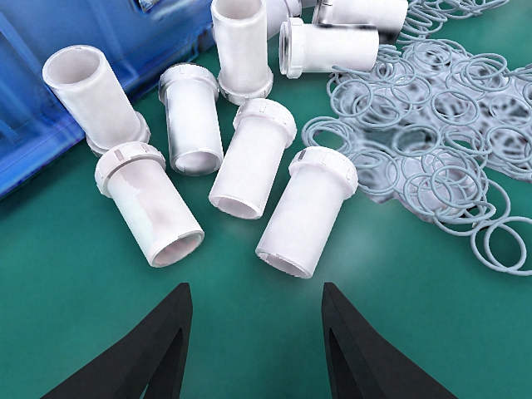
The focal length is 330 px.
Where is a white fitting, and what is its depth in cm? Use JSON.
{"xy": [298, 242], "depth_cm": 12.4}
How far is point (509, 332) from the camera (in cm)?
13.2
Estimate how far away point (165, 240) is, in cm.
12.6
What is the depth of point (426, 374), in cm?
6.9
